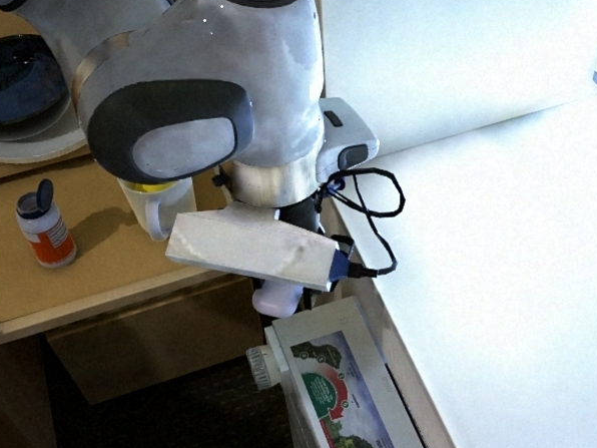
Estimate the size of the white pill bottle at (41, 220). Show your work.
Actual span ≈ 10.6 cm
Edge pixels: (30, 191), (59, 267)
Apparent span = √((59 - 30)² + (267 - 191)²) = 81 px
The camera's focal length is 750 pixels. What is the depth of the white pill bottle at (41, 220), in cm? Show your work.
Depth = focal length × actual span / apparent span = 750 × 10.6 / 81 = 98.1 cm
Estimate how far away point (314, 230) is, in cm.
67.0
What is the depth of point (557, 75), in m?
0.987
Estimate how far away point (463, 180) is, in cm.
95.9
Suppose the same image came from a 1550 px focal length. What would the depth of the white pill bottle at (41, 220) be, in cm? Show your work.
Depth = focal length × actual span / apparent span = 1550 × 10.6 / 81 = 202.8 cm
